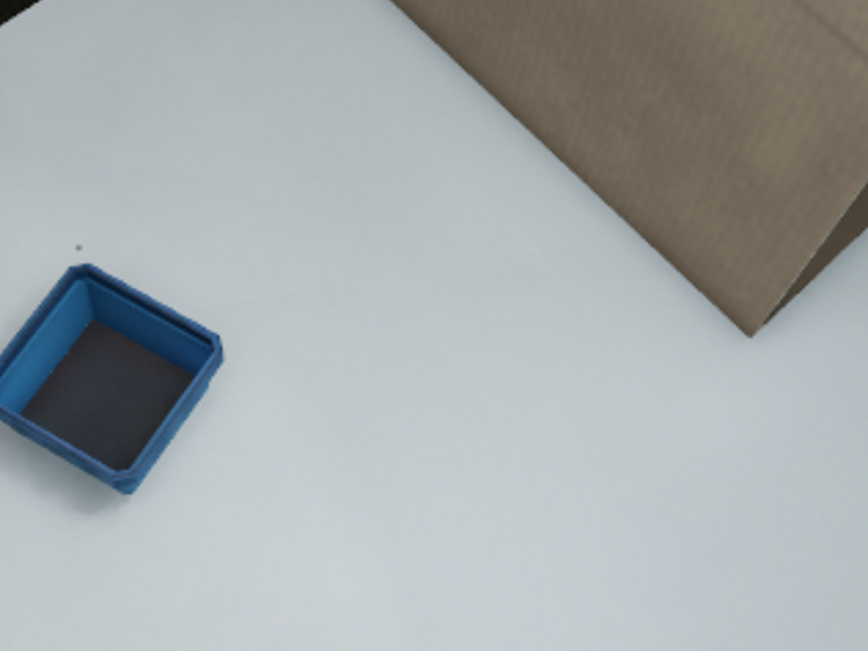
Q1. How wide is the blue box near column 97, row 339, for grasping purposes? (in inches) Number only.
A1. 4.6

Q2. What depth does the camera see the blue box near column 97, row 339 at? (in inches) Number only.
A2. 34.5

